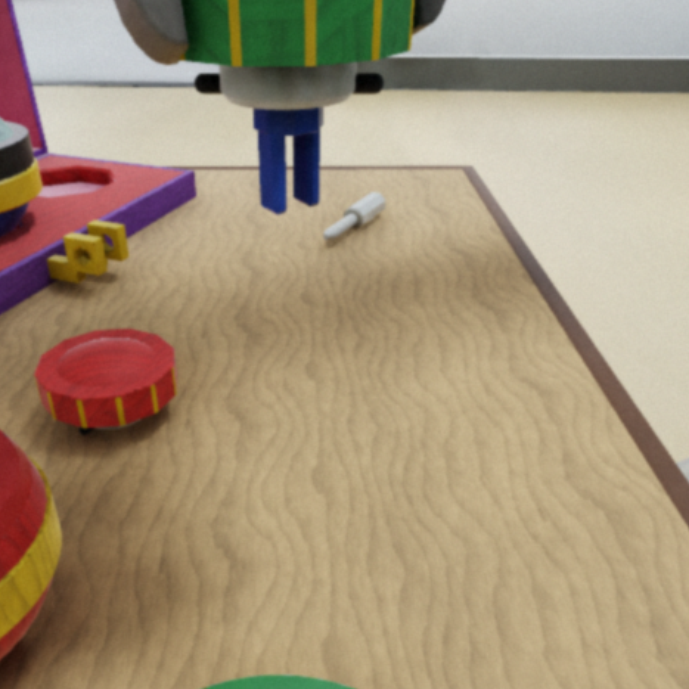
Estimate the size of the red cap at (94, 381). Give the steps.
Physical size ≈ 4.5 cm
Endpoints: (38, 393), (175, 365)
Size in pixels = sqrt((175 - 38)^2 + (393 - 365)^2) = 140 px
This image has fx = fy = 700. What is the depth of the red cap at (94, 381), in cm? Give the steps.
Distance from the camera = focal length * physical size / size in pixels = 700 * 4.5 / 140 = 22.5 cm
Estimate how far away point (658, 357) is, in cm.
84.3
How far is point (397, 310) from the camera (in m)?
0.307
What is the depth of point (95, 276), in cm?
33.9
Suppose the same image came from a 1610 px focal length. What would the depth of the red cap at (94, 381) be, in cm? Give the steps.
Distance from the camera = focal length * physical size / size in pixels = 1610 * 4.5 / 140 = 51.8 cm
